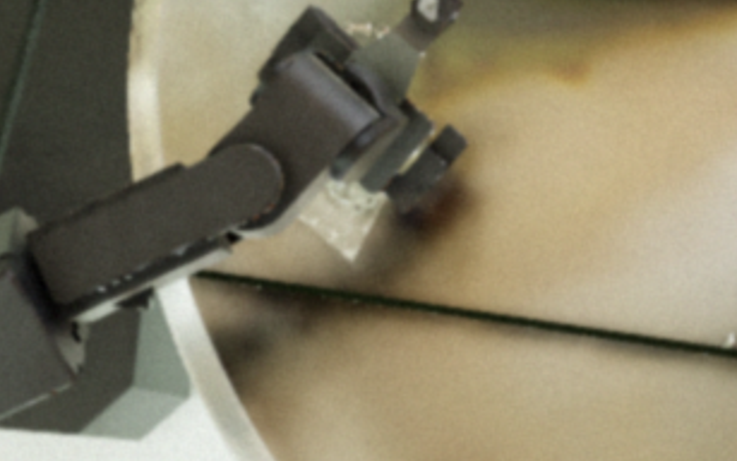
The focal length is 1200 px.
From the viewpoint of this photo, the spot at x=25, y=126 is 152.4 centimeters away.
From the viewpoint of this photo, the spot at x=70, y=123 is 151.3 centimeters away.
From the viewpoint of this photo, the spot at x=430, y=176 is 82.9 centimeters away.
